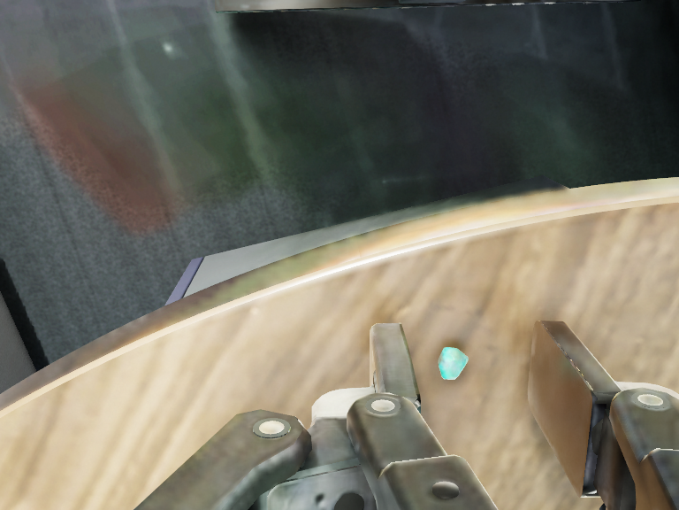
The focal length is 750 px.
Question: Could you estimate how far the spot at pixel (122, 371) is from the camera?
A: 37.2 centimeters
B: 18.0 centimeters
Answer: B

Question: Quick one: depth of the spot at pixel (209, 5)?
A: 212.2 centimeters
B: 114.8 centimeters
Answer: B

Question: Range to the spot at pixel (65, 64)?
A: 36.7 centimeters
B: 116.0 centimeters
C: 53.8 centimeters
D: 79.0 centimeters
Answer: B

